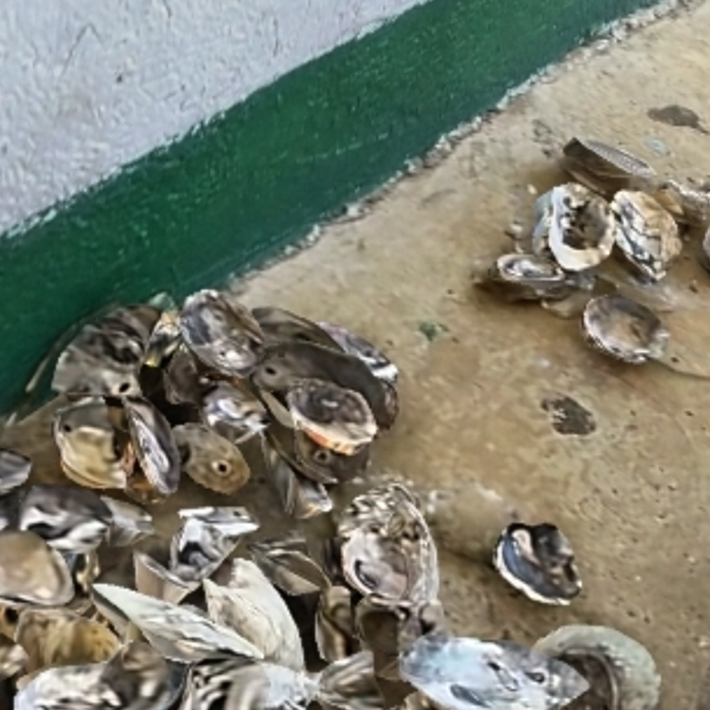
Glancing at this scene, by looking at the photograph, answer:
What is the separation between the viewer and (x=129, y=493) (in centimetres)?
62.3

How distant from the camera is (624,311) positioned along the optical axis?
0.773 metres

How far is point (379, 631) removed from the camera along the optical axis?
561mm

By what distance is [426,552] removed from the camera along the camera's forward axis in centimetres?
59.2

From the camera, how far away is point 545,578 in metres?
0.632

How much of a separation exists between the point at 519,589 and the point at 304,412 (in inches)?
4.94

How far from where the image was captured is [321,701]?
0.510m

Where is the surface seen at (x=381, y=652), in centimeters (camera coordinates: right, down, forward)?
(1.1, 11.9, 55.5)

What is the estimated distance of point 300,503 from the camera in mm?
618

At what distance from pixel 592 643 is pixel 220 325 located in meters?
0.224

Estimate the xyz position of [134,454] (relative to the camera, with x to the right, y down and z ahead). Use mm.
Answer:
(-102, 46, 641)

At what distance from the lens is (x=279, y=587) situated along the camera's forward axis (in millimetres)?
600

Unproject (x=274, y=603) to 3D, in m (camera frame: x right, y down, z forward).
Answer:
(-0.031, 0.097, 0.540)

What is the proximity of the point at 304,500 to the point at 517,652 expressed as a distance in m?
0.115

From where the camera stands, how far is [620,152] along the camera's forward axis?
2.883 feet
